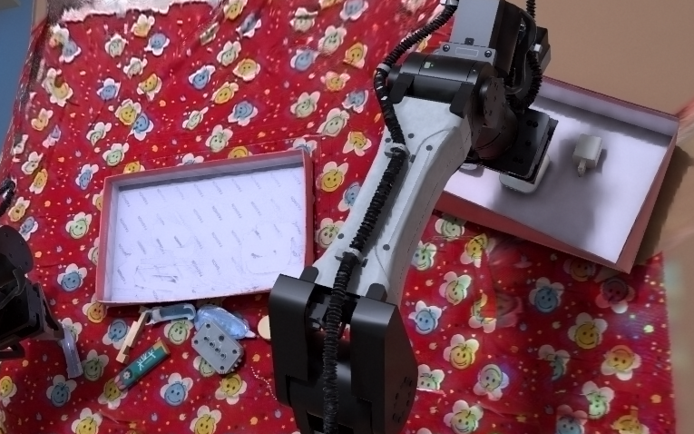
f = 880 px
range delta the spot at [75, 64] minus the light blue correction tape at [231, 324]	26.6 centimeters.
distance from the light blue correction tape at [231, 324] to the white charger plug at [581, 158]	46.2 centimeters.
the teal lighter at [152, 358] depth value	110.4 centimeters.
the white charger plug at [581, 158] z distance from camera	99.7 centimeters.
the spot at [225, 421] camera range	105.9 centimeters.
camera-nearest of the spot at [259, 388] and the spot at [195, 68]	The spot at [259, 388].
